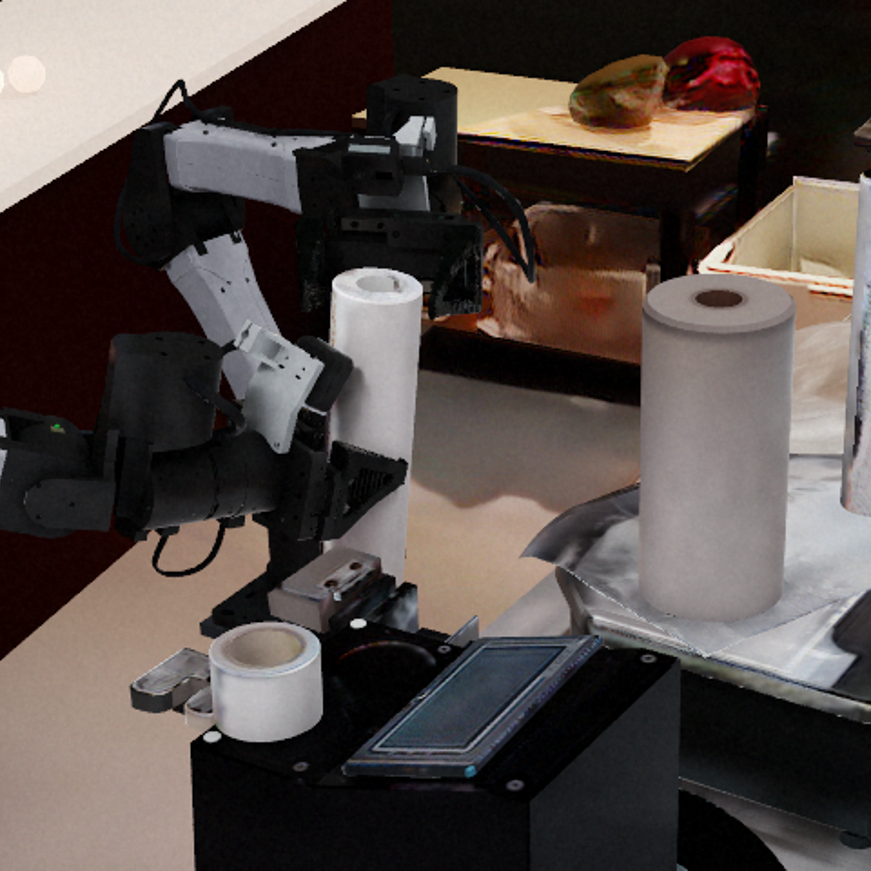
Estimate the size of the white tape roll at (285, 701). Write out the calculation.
Physical span ≈ 5.9 cm
Edge pixels: (210, 684), (320, 679)
Apparent span = √((320 − 210)² + (684 − 679)²) = 110 px
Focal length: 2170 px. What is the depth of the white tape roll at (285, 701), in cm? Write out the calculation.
Depth = focal length × physical span ÷ apparent span = 2170 × 5.9 ÷ 110 = 116.4 cm
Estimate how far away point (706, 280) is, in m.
1.68
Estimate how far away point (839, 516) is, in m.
1.86
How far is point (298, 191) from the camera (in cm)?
175.3
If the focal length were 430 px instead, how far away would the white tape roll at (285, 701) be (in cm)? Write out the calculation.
Depth = focal length × physical span ÷ apparent span = 430 × 5.9 ÷ 110 = 23.1 cm
